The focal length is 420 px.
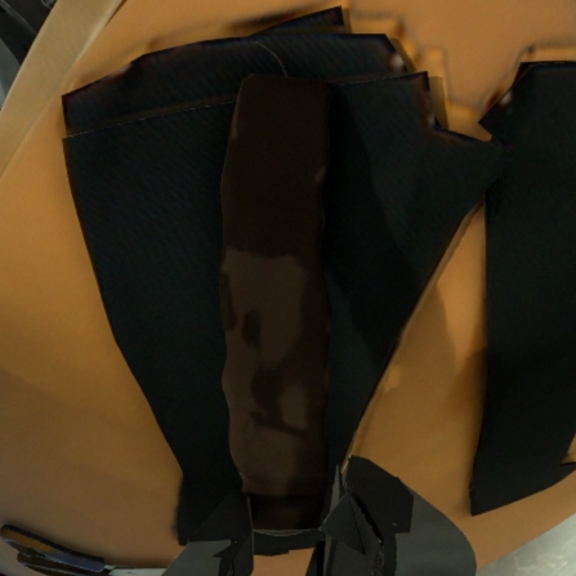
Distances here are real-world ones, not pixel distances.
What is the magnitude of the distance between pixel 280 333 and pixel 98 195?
0.064 meters

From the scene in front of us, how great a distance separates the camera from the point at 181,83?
3.70 inches

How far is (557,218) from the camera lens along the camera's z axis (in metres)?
0.117

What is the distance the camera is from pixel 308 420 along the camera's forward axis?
95 mm

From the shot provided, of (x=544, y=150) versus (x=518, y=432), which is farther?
(x=518, y=432)

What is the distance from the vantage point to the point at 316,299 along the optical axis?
0.093 metres

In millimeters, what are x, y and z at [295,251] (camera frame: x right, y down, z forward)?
(2, -8, 92)

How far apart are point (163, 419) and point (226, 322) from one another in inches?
3.13

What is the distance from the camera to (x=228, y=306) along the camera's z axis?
0.093 meters

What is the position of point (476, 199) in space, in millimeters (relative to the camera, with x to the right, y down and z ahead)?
(55, -25, 111)

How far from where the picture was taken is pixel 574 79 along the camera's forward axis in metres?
0.094

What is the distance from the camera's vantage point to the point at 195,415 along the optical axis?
0.150m

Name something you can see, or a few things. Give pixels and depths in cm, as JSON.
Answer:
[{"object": "dark brown fabric strip", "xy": [286, 137], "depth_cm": 9.1}, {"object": "blue handled scissors", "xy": [43, 550], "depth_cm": 22.4}]

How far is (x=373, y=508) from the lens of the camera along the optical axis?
0.075 meters

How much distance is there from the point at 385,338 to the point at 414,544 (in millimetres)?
75

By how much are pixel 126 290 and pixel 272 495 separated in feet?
0.241

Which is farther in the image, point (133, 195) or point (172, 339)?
point (172, 339)
